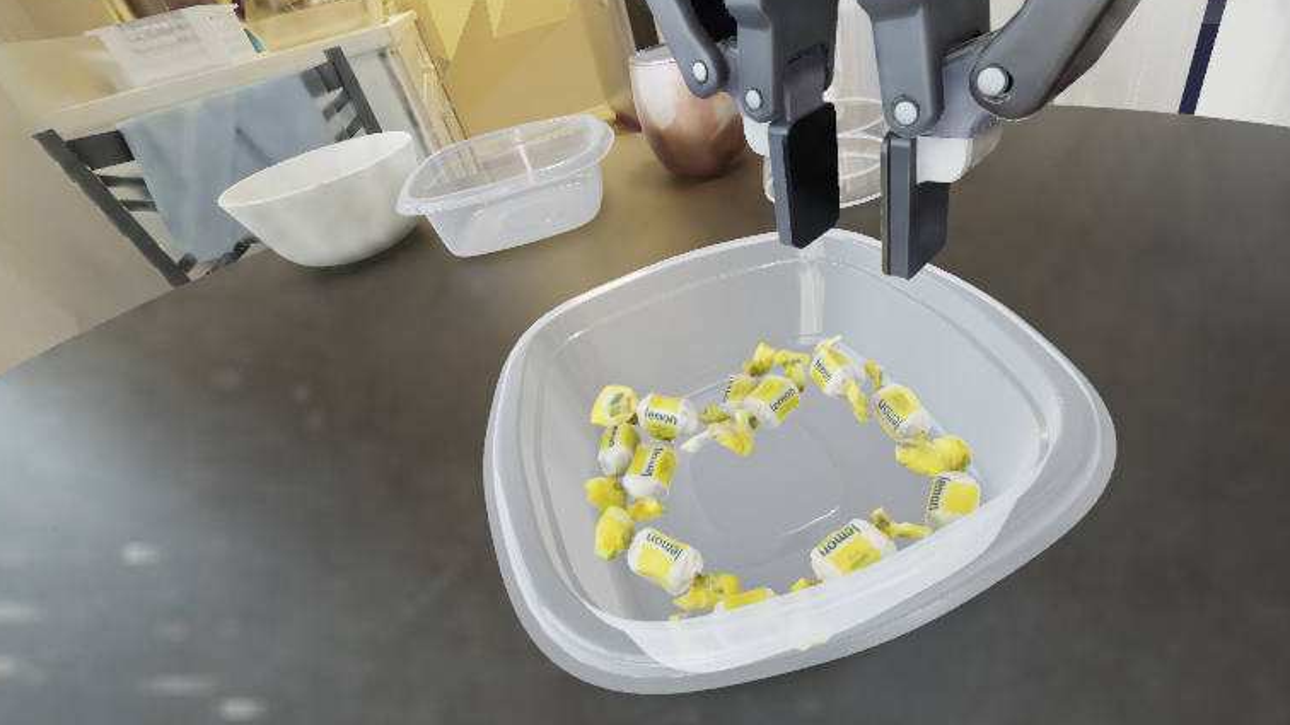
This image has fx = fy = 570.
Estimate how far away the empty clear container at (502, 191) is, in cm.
42.1
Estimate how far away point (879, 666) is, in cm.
15.6
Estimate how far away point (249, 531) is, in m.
0.254
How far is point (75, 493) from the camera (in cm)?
30.8
